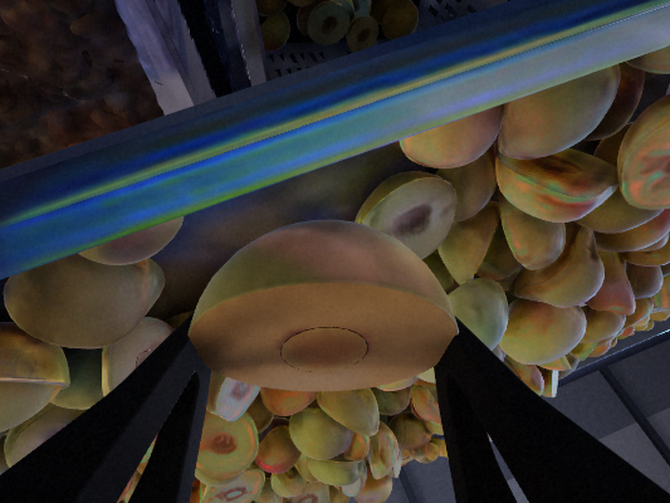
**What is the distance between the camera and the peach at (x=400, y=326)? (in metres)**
0.091 m

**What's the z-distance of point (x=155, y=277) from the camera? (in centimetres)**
21.9 cm

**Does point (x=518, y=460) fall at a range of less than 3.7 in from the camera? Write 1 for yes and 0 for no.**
1

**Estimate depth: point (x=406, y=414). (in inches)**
19.7 in

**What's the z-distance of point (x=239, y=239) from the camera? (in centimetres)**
23.5 cm

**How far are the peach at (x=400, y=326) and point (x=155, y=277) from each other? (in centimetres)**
16.9 cm

